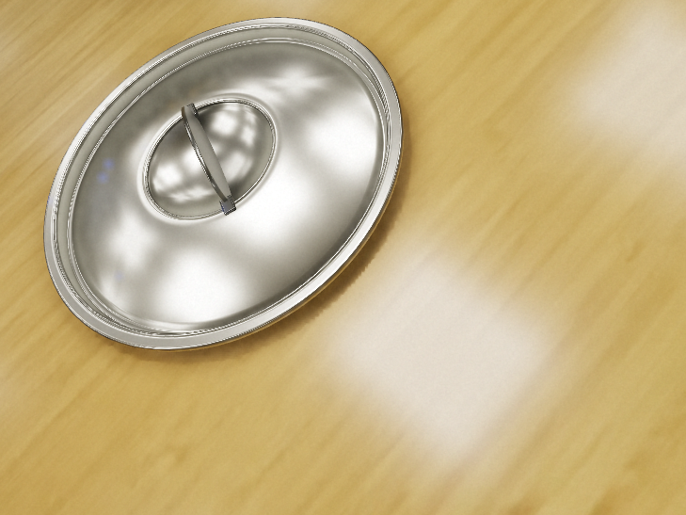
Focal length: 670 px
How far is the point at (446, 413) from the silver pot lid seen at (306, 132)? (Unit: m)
Looks like 0.093 meters.
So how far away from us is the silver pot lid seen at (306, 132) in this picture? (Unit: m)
Looks like 0.201 meters.
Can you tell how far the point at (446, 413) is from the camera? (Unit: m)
Estimated at 0.159 meters.
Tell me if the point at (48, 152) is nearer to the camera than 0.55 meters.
Yes
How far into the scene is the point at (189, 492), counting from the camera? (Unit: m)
That's 0.171 meters.
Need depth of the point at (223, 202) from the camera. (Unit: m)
Looks like 0.196 meters.
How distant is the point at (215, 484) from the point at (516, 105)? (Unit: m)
The distance is about 0.131 meters.
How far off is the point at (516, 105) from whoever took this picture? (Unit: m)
Approximately 0.191 meters.
